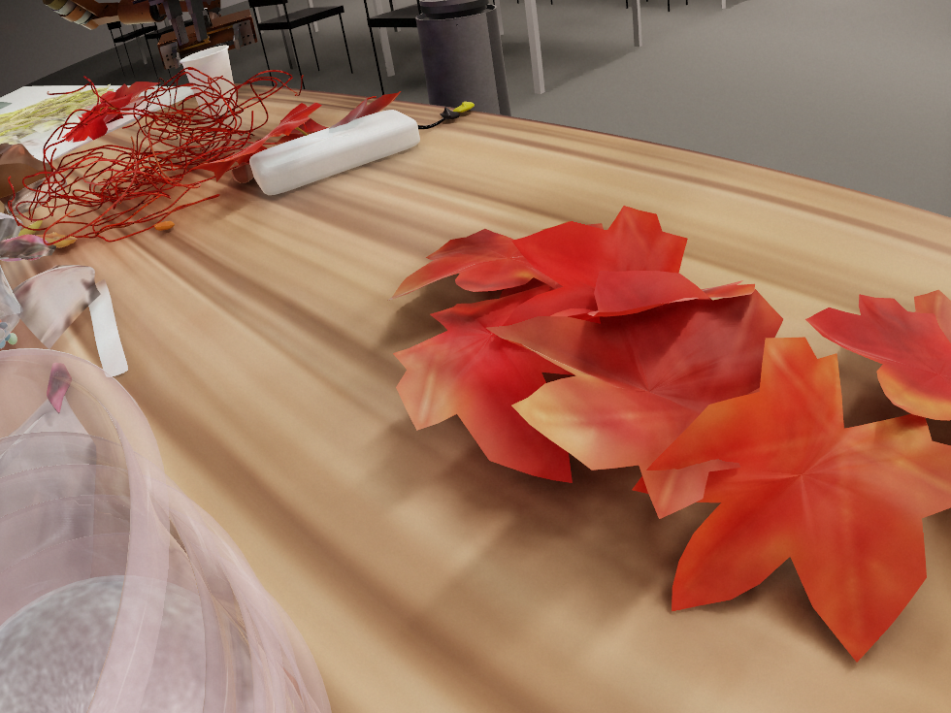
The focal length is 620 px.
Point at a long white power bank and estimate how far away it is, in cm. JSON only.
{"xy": [391, 135], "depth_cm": 53.7}
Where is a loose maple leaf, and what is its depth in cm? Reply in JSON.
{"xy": [921, 355], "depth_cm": 21.2}
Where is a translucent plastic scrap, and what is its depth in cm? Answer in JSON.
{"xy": [71, 292], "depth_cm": 39.8}
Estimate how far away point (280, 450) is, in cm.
26.9
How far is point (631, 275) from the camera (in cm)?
24.9
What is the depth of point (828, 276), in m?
0.31
